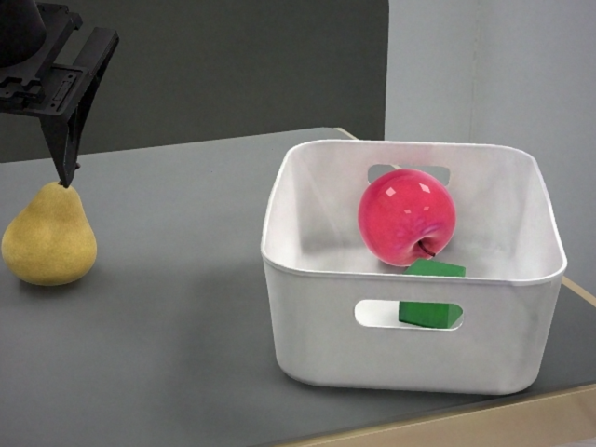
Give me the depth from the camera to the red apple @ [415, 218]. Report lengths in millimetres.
1023 millimeters
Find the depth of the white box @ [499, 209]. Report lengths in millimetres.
1095 millimeters
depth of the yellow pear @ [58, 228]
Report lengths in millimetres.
1005 millimeters
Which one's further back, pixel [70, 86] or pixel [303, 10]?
pixel [303, 10]
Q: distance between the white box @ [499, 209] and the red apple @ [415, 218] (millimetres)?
107 millimeters
